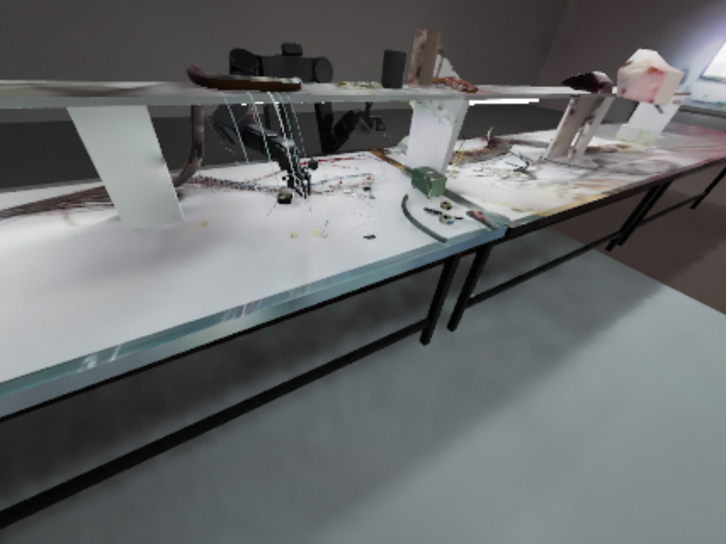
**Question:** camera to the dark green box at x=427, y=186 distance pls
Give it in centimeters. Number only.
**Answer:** 114.3

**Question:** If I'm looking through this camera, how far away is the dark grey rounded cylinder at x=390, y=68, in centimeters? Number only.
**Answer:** 95.1

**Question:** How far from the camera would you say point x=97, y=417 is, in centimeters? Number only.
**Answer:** 111.0

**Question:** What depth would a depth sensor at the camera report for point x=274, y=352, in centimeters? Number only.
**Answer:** 140.3

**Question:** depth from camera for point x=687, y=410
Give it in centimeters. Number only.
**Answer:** 134.3

